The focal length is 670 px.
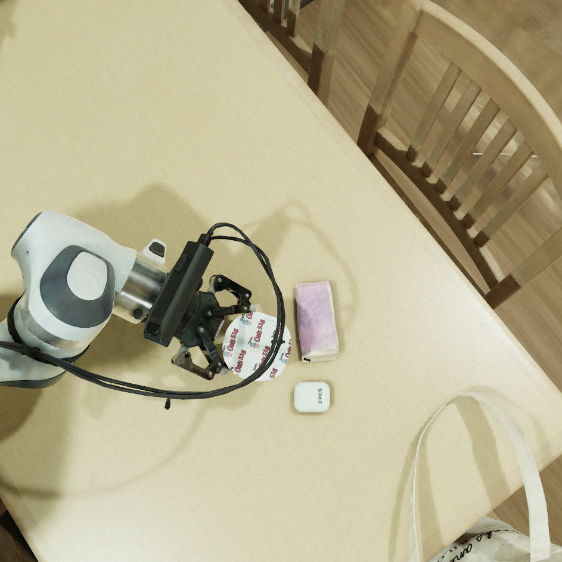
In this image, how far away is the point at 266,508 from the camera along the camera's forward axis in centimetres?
95.8

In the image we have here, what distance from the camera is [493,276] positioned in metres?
1.29

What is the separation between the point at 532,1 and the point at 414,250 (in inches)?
55.69

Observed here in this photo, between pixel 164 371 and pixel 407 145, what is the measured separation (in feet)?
3.94

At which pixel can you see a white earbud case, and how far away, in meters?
[310, 392], 0.979 meters

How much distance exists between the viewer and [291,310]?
103.6 centimetres

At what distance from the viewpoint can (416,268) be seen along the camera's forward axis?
1.04 metres

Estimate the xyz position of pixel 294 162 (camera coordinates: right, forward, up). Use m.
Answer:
(0.022, 1.103, 0.194)

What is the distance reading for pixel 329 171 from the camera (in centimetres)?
109.6

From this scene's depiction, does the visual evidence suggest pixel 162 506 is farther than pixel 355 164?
No

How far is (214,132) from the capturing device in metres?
1.12

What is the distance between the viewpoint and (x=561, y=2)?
2.05 metres

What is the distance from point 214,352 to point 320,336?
0.546 feet

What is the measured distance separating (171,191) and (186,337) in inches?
11.32

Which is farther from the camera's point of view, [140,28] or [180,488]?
[140,28]

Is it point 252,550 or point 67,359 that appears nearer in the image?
point 67,359

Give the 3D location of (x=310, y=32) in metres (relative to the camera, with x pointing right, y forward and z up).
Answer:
(0.091, 2.061, 0.759)

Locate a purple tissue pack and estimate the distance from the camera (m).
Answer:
(319,301), 1.015 m

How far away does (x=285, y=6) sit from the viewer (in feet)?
6.65
